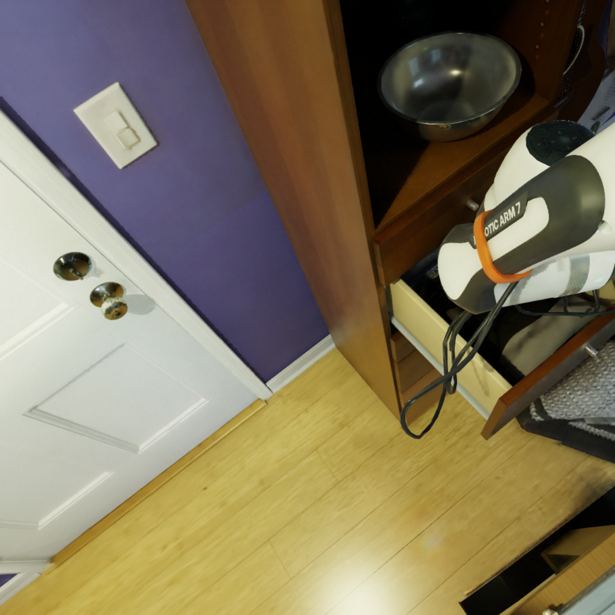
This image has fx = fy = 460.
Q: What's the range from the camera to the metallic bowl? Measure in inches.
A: 29.0in
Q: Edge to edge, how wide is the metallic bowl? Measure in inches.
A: 7.7in
